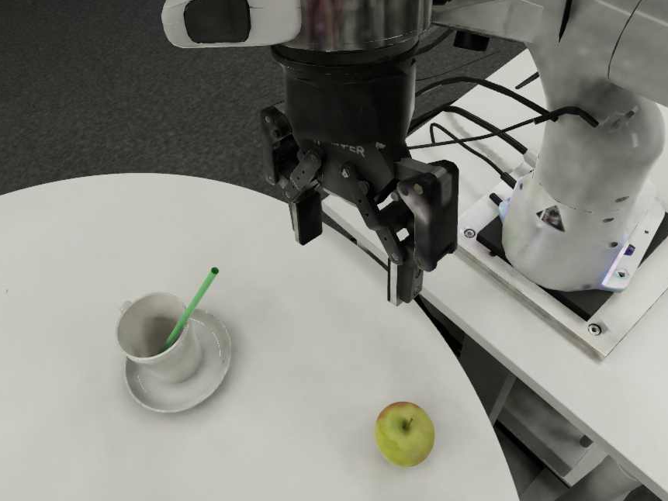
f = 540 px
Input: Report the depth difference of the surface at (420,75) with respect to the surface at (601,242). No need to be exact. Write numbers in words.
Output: one hundred fifty-three centimetres
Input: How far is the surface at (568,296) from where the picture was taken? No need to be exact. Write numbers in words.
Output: sixty-eight centimetres
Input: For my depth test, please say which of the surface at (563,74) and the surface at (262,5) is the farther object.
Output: the surface at (563,74)
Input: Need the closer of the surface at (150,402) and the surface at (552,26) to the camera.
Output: the surface at (552,26)
